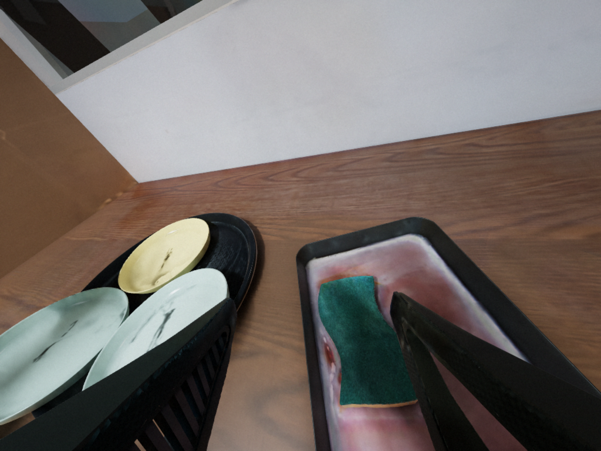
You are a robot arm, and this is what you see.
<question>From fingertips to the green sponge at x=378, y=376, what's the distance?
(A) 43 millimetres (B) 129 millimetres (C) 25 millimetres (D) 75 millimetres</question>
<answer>(B)</answer>
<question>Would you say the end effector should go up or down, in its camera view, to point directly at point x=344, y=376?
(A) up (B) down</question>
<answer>(B)</answer>
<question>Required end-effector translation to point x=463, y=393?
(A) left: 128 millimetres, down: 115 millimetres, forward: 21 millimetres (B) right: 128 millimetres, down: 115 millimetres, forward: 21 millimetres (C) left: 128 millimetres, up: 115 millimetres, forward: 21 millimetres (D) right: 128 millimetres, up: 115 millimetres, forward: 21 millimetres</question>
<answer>(B)</answer>
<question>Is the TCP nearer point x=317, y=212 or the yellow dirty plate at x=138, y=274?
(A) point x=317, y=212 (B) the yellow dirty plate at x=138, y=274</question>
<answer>(A)</answer>
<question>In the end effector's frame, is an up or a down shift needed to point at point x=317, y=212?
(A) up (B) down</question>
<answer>(B)</answer>
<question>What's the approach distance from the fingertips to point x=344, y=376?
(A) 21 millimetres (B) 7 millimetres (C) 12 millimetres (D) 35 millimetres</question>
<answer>(D)</answer>
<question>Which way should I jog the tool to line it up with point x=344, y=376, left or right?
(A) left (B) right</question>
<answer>(B)</answer>
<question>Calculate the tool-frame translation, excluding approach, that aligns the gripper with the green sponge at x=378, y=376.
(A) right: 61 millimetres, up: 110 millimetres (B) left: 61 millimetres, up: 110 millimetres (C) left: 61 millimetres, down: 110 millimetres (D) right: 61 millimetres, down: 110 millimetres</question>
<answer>(D)</answer>
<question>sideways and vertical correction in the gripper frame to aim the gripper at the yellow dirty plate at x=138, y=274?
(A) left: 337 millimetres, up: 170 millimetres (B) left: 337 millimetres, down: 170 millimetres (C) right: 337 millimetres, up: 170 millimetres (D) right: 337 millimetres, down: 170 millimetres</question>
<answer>(B)</answer>
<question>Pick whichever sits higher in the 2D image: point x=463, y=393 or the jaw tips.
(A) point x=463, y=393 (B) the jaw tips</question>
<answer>(B)</answer>
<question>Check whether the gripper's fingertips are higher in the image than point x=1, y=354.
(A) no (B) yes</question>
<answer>(B)</answer>
